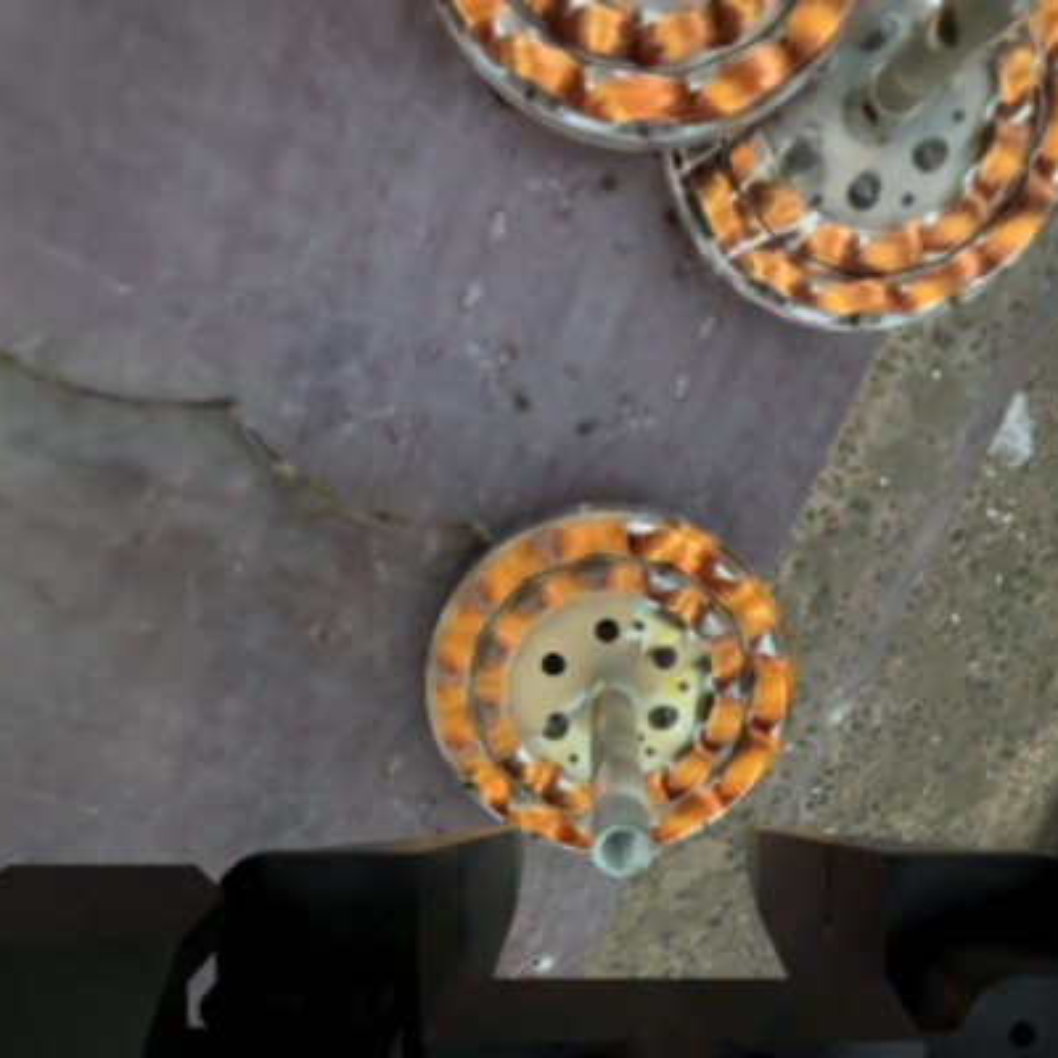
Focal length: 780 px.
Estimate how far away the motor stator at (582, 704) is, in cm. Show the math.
Actual size ≈ 12.2 cm
Edge pixels: (481, 806), (735, 552)
Size in the image = √((735 - 481)² + (806 - 552)²) = 359 px
Depth = focal length × actual size / size in the image = 780 × 12.2 / 359 = 26.5 cm
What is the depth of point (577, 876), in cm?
33.1
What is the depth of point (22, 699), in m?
0.243
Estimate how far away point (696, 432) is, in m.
0.286
